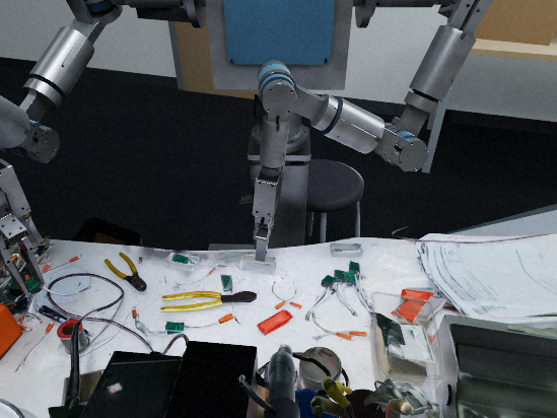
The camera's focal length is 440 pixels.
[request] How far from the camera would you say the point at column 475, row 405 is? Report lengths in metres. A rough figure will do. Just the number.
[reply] 0.59
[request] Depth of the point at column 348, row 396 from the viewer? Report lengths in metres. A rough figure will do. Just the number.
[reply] 0.64
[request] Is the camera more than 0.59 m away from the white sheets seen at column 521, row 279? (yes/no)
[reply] Yes
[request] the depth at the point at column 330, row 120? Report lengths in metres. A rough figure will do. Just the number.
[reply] 0.78
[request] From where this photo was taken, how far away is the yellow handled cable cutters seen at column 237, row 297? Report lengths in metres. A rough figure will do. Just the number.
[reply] 0.88
